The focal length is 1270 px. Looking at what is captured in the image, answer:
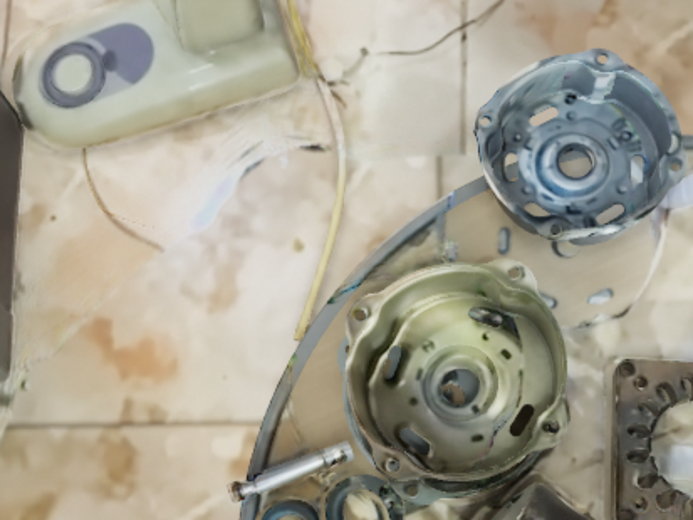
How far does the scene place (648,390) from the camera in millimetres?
545

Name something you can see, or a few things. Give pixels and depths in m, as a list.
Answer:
- olive metal housing [474,433]: 0.526 m
- grey metal housing [594,104]: 0.601 m

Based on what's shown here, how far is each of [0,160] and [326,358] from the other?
58.7 centimetres

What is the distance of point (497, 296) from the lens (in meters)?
0.533

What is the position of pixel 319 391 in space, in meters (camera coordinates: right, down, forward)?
(-0.012, 0.059, 0.567)

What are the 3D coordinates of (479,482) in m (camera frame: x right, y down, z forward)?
(0.058, 0.097, 0.549)

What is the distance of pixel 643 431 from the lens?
0.549 m

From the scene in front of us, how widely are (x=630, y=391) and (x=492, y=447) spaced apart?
0.226ft

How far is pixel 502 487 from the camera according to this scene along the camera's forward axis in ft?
1.796

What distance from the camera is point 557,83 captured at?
598 millimetres

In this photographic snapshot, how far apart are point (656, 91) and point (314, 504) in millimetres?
239

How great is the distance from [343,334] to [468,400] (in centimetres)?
6.5

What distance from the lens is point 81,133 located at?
1.100 meters

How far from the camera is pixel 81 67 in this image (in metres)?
1.088

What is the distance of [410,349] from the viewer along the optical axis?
0.543 m
